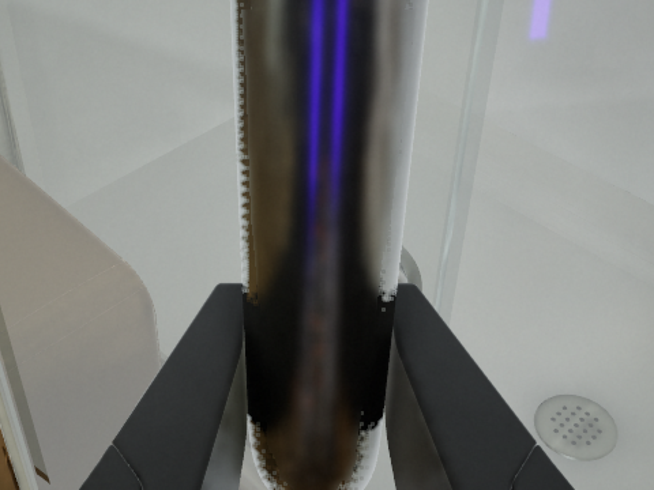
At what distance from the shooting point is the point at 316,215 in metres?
0.098

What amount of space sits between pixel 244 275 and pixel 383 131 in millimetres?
28

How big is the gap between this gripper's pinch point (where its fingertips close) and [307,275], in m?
0.032

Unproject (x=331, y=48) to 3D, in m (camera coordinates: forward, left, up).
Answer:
(0.085, 0.000, 0.017)

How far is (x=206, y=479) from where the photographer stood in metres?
0.099

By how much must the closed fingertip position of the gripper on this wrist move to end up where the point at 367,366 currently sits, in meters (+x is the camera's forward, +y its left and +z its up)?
(-0.018, -0.009, -0.006)

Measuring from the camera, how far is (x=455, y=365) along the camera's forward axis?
114 mm

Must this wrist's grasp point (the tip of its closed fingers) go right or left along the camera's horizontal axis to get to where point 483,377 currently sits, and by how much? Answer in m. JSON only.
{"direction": "right", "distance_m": 0.022}

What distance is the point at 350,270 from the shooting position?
0.104 meters

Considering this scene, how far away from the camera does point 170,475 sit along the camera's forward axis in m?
0.097

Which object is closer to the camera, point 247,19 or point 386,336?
point 247,19

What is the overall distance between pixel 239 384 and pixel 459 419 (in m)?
0.028

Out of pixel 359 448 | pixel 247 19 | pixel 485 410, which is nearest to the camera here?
pixel 247 19

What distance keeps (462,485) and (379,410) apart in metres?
0.031

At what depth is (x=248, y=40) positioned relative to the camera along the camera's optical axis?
3.48 inches

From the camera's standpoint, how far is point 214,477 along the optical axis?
0.104 m

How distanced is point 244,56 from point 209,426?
40 millimetres

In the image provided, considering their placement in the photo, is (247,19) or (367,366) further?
(367,366)

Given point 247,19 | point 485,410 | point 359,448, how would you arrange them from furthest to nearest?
point 359,448 > point 485,410 > point 247,19

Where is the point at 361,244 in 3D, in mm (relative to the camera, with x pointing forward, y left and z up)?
(102, -4, 0)

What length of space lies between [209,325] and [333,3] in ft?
0.168

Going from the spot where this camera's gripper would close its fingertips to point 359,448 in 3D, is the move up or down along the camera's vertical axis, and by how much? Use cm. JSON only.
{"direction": "down", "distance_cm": 1.8}

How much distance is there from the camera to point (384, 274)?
108 millimetres

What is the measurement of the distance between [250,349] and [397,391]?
1.9cm

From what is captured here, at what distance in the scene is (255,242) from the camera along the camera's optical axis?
0.105m

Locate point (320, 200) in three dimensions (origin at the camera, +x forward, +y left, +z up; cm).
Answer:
(9.7, 0.1, 0.4)
